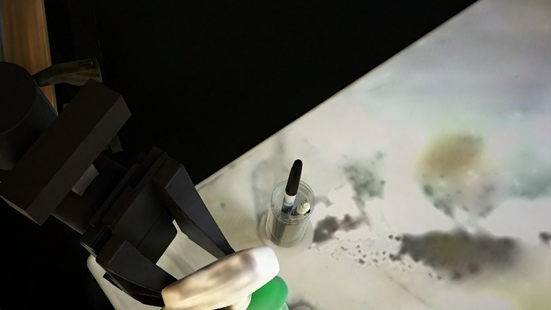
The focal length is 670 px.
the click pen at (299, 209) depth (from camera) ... 2.1 feet
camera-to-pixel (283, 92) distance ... 6.4 feet
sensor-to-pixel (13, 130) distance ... 1.4 feet
